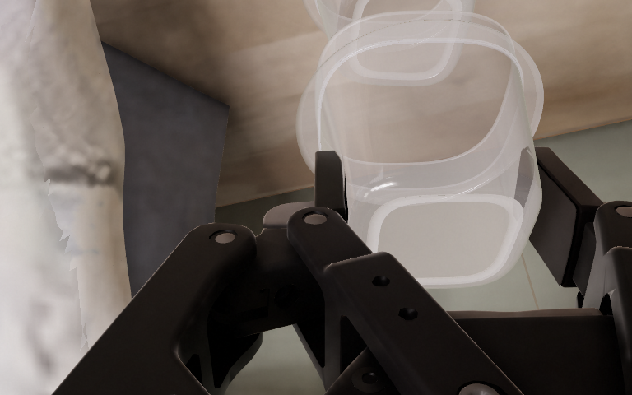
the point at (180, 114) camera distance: 28.0 centimeters.
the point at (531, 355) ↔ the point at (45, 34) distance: 15.5 centimeters.
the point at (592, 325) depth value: 9.4 centimeters.
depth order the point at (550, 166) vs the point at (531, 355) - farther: The point at (550, 166).
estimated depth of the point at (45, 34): 17.0 centimeters.
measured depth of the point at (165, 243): 23.5 centimeters.
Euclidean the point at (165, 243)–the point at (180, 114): 7.3 centimeters.
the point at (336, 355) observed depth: 10.3 centimeters.
